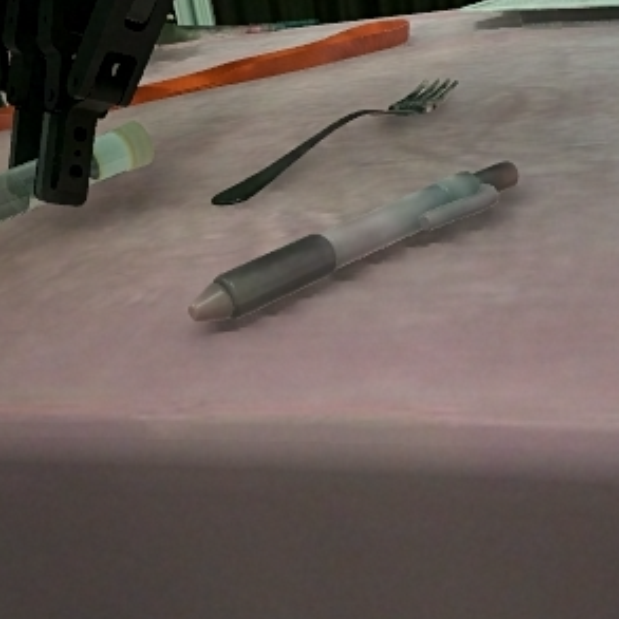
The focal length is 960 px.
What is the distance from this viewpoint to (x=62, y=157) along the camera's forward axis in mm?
409

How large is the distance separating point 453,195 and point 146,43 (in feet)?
0.463

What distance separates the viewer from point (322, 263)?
31.6 cm

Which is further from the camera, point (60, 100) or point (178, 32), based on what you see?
point (178, 32)

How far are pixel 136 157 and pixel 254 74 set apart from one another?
26.3cm

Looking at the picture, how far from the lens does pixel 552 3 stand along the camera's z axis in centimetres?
70.3

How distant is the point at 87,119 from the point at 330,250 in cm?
15.1

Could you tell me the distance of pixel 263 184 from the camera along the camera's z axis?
1.420 ft

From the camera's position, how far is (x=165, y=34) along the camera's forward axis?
2.842ft

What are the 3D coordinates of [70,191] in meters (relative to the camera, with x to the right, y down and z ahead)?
(-0.102, -0.050, 0.417)

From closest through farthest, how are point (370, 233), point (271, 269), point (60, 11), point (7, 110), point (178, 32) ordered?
point (271, 269) < point (370, 233) < point (60, 11) < point (7, 110) < point (178, 32)

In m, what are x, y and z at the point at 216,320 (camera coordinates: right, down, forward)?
(-0.029, 0.004, 0.301)

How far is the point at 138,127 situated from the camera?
17.71 inches

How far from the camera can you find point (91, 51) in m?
0.383

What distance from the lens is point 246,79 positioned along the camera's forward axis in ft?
2.259

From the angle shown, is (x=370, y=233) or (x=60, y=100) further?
(x=60, y=100)

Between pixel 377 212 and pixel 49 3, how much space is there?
170mm
